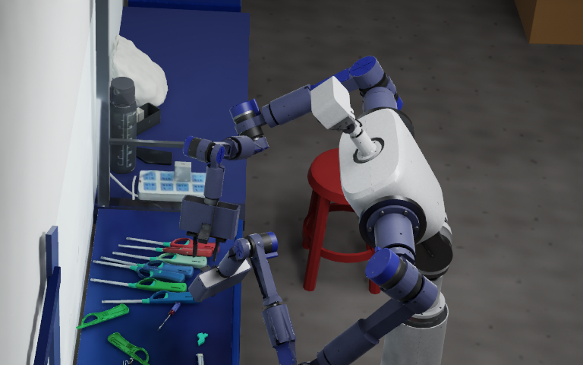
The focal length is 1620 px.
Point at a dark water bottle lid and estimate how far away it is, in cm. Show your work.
Location: (123, 99)
Edge pixels: (122, 76), (122, 107)
Apparent size = 107 − 76 = 31 px
Real size ≈ 9.1 cm
Distance from the camera = focal length × real size ÷ apparent size = 1620 × 9.1 ÷ 31 = 475.5 cm
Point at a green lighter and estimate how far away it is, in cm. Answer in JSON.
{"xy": [167, 287], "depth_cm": 447.5}
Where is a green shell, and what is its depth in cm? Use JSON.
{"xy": [125, 344], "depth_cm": 429.9}
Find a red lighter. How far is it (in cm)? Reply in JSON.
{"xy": [189, 245], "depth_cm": 462.8}
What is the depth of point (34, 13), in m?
3.07
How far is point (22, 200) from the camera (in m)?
3.02
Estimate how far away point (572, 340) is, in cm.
557.4
